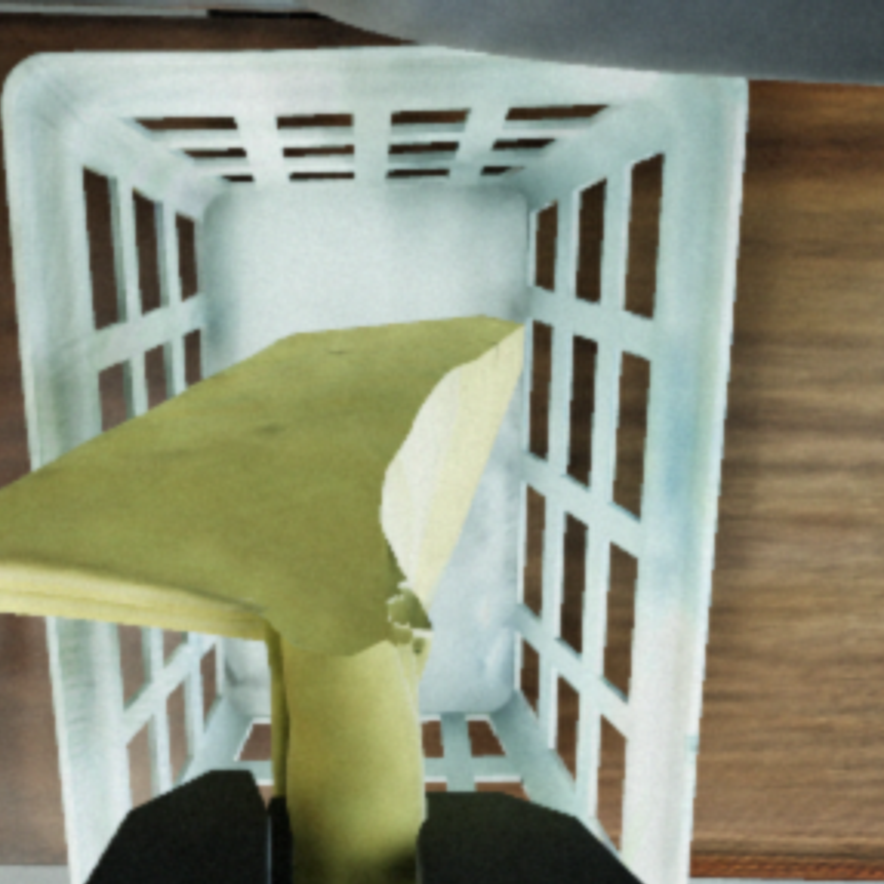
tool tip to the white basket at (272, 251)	161 mm
